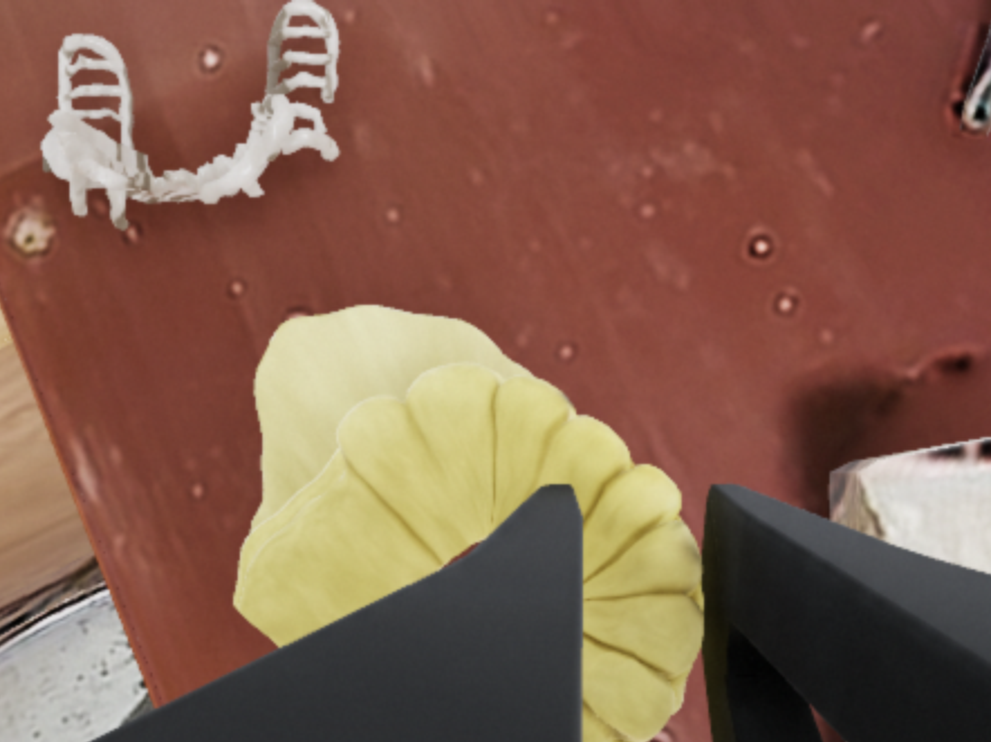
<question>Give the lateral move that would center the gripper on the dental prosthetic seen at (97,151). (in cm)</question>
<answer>6.9 centimetres to the left</answer>
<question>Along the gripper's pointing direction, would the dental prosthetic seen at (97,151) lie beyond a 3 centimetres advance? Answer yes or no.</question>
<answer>yes</answer>
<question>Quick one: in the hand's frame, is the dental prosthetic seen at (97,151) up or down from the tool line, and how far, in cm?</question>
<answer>2.0 centimetres up</answer>
